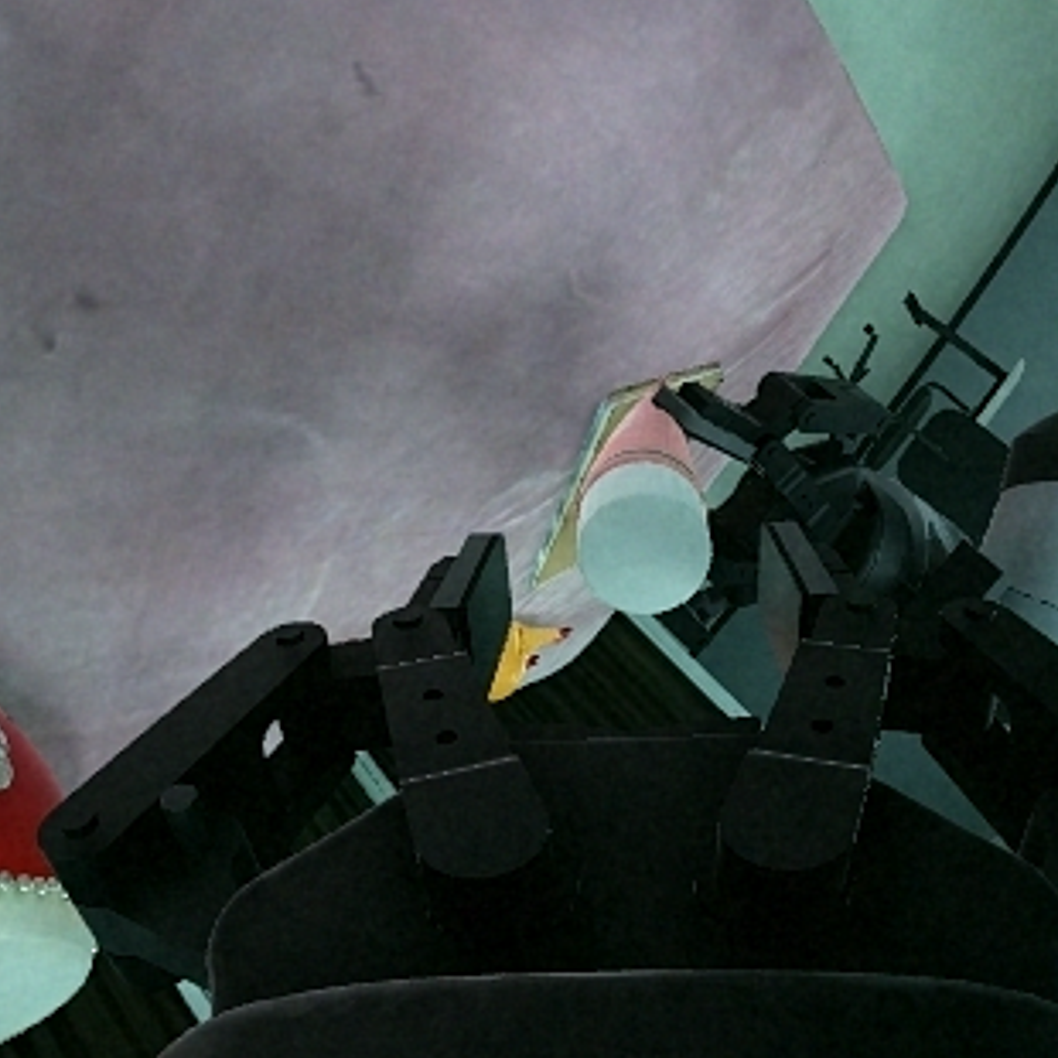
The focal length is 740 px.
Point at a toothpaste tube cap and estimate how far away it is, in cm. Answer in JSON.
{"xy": [633, 561], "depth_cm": 17.1}
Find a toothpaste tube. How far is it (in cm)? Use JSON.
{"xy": [643, 435], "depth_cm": 20.9}
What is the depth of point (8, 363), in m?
0.197
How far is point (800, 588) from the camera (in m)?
0.119
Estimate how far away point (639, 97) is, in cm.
34.1
